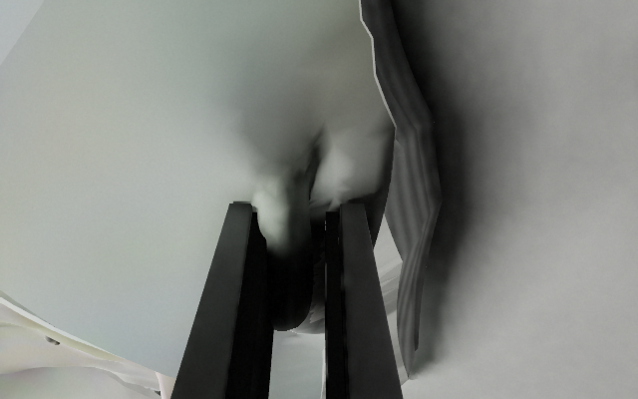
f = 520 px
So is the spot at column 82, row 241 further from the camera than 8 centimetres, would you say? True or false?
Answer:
true
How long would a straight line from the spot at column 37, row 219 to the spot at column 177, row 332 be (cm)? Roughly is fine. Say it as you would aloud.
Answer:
four centimetres
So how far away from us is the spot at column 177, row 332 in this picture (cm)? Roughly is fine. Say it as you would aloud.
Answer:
twelve centimetres
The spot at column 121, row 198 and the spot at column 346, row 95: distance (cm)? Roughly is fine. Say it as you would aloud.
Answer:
five centimetres
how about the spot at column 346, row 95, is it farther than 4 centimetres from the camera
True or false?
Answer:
true
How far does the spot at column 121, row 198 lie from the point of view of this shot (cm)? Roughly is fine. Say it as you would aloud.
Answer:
ten centimetres
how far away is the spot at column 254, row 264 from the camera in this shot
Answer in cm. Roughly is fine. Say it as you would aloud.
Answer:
eight centimetres
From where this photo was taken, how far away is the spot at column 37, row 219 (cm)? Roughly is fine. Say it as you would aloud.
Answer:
ten centimetres
